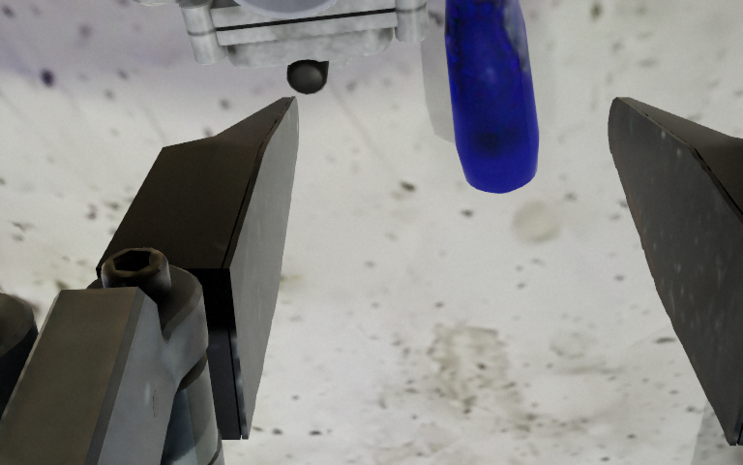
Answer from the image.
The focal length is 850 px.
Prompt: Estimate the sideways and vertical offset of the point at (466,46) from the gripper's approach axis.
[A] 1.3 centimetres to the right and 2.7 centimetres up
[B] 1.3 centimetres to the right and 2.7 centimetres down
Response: [B] 1.3 centimetres to the right and 2.7 centimetres down

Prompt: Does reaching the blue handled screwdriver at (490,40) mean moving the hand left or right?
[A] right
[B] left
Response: [A] right

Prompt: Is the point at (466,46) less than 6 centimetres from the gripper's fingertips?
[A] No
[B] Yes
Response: [A] No

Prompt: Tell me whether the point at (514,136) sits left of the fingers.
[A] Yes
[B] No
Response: [B] No

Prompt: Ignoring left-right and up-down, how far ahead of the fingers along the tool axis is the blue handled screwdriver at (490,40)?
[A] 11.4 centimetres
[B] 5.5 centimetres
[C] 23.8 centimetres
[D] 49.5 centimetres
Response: [A] 11.4 centimetres

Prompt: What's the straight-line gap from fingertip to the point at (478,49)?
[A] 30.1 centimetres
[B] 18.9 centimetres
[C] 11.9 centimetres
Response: [C] 11.9 centimetres

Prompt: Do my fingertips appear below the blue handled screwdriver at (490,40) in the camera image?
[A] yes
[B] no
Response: [A] yes

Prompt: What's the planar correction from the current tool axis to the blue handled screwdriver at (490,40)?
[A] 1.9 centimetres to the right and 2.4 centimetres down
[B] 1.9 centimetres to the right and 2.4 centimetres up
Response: [A] 1.9 centimetres to the right and 2.4 centimetres down

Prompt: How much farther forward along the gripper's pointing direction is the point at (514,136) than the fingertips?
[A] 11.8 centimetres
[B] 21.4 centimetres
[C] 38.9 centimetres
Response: [A] 11.8 centimetres

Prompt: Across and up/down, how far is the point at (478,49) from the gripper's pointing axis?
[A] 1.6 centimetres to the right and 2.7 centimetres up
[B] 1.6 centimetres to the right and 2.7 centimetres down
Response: [B] 1.6 centimetres to the right and 2.7 centimetres down

